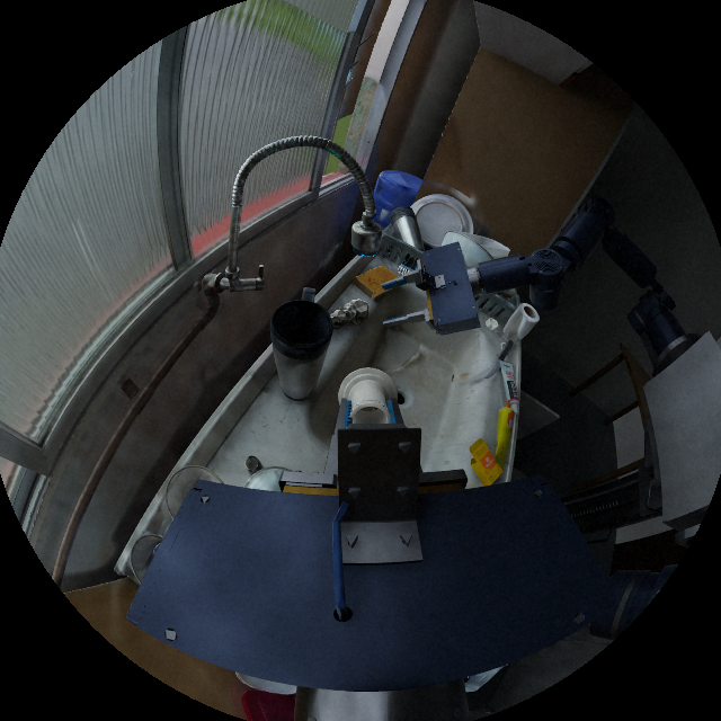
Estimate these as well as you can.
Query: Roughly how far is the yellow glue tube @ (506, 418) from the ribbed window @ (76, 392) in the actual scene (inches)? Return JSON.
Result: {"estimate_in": 30.8}
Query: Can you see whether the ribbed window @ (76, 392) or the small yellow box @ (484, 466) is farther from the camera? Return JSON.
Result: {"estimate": "small yellow box"}
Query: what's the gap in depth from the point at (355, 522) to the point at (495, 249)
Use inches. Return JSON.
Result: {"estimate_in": 21.3}
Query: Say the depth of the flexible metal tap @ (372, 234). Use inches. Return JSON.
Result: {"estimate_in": 14.0}
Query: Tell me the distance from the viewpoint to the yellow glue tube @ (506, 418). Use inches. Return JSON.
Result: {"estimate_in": 18.6}
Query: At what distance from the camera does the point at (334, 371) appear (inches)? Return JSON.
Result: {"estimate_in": 19.0}
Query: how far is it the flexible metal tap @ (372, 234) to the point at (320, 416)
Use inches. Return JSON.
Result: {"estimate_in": 12.6}
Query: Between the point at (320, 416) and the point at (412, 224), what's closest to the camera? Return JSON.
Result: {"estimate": "point at (320, 416)"}
